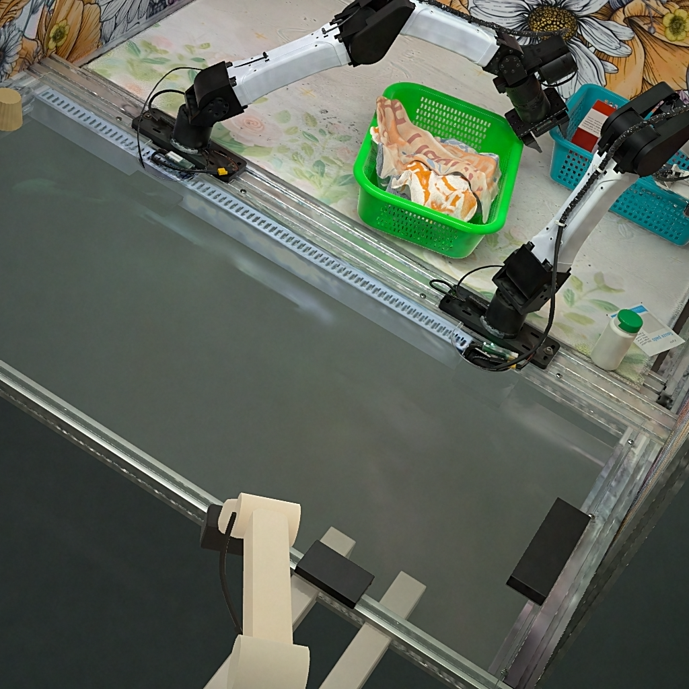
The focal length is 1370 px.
The estimated depth of the green basket at (369, 194) from the camera is 2.24 meters.
Taking depth into account, the peach patterned cloth at (391, 130) and the white bottle at (609, 340) are 0.54 meters apart.
The estimated depth of the spot at (673, 459) from the camera is 1.76 meters.
